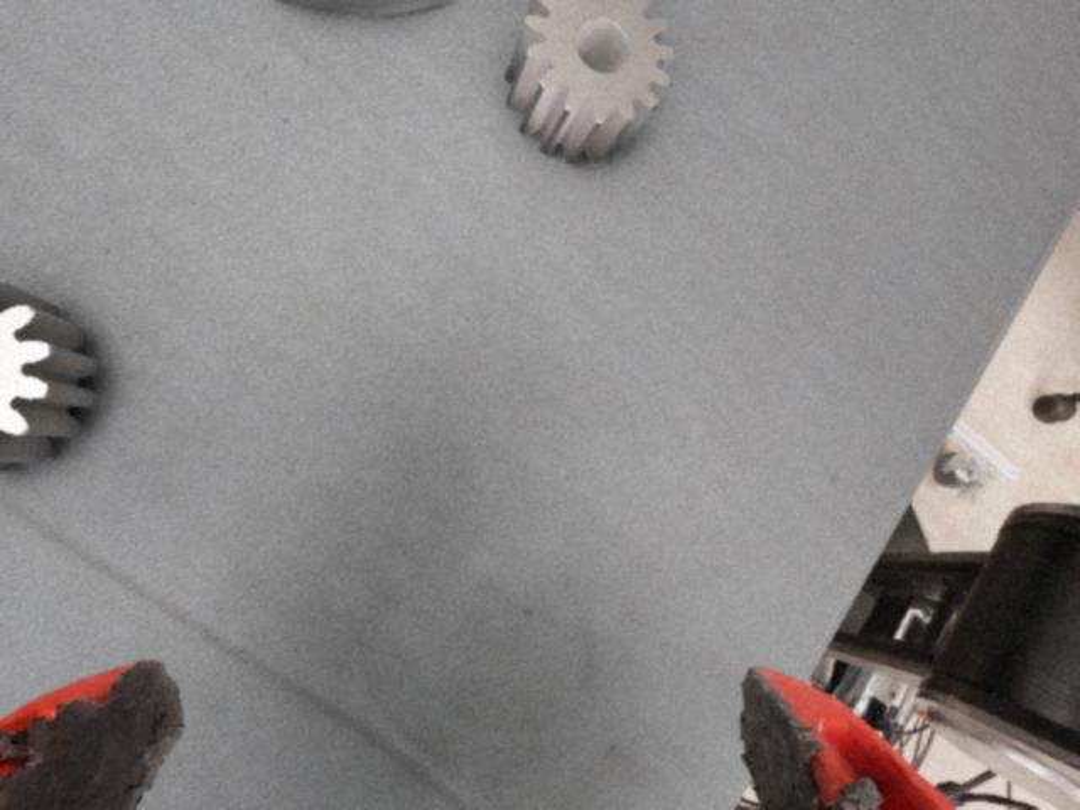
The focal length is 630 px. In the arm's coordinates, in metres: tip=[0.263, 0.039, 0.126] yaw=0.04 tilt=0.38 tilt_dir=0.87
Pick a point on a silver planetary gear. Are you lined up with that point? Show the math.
Silver planetary gear: pixel (583, 76)
Going straight down, the gripper lands at: (409, 567)
Offset right in the image ~ 0.040 m
Offset up in the image ~ 0.127 m
Image right, in the arm's axes = (cos(yaw), sin(yaw)) = (cos(0.04), sin(0.04)) = (0.999, 0.040)
Image up, in the arm's axes = (-sin(yaw), cos(yaw)) = (-0.040, 0.999)
Move = offset right * image right + offset up * image up = 0.040 * (0.999, 0.040) + 0.127 * (-0.040, 0.999) = (0.035, 0.128) m
New position = tip + move = (0.263, 0.039) + (0.035, 0.128) = (0.298, 0.167) m
Length of the move = sqrt(0.035**2 + 0.128**2) = 0.133 m
Lined up (within 0.02 m)? 0.133 >= 0.02, so no
